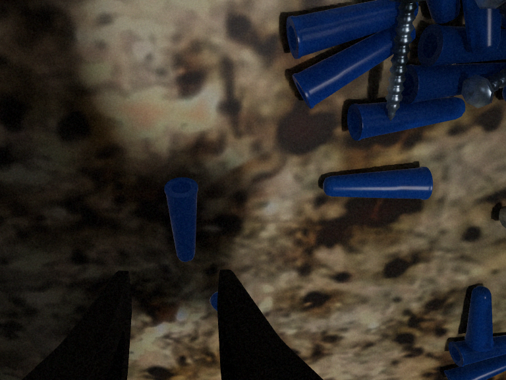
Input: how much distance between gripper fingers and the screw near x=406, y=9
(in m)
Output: 0.085 m
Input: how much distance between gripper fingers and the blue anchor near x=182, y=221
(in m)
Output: 0.018 m
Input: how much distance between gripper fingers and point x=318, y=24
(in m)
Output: 0.073 m
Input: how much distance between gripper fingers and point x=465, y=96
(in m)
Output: 0.085 m
